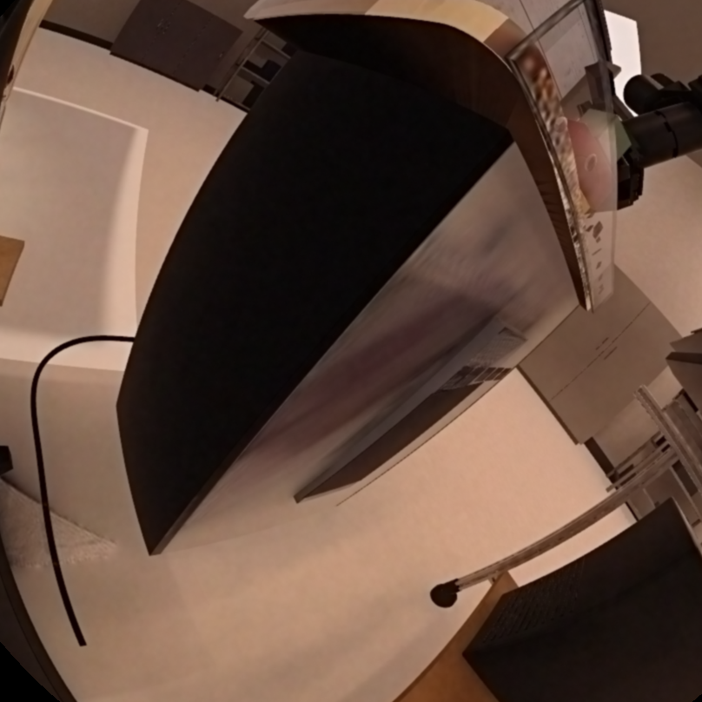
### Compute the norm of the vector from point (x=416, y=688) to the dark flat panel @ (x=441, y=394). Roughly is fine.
33 cm

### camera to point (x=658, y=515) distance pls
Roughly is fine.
26 cm

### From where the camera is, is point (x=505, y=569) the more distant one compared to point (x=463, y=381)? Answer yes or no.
yes

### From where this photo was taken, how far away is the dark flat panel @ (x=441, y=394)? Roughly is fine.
26 cm

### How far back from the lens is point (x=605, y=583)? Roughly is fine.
23 cm

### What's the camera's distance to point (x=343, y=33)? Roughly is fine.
11 cm

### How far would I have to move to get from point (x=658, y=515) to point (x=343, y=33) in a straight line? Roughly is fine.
54 cm

